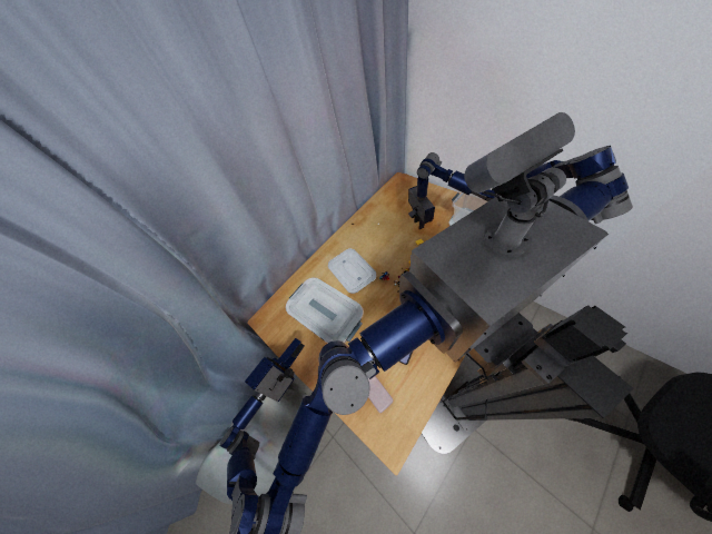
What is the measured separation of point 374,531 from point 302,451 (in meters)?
1.32

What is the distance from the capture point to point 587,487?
1211 mm

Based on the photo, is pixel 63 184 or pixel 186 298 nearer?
pixel 63 184

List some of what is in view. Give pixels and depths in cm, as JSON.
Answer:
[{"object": "white box lid", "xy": [354, 280], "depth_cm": 121.5}]

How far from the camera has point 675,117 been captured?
766mm

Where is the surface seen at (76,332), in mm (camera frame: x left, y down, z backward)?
(656, 153, -556)

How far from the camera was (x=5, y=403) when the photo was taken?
1.523ft

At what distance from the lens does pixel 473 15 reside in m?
0.87

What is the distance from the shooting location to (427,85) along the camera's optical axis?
1135 millimetres

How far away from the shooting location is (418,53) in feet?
3.51

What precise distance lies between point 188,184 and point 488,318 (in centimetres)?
82.5

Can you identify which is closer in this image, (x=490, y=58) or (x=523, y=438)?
(x=490, y=58)

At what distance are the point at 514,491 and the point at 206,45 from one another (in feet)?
7.19

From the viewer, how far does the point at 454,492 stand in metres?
1.27

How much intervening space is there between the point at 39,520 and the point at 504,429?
75.87 inches

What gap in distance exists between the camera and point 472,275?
1.306 feet

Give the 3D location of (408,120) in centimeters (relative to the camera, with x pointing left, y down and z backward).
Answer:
(-29.7, -82.1, -133.1)

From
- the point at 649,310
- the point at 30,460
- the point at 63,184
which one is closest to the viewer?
the point at 63,184
